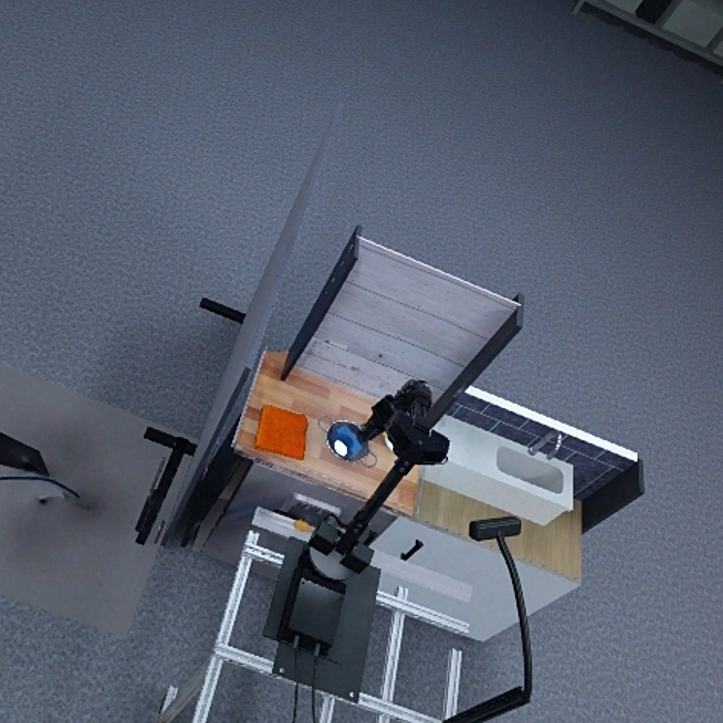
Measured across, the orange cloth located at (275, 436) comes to 0.1m.
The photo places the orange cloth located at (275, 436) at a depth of 1.6m.
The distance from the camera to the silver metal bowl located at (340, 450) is 1.6m.
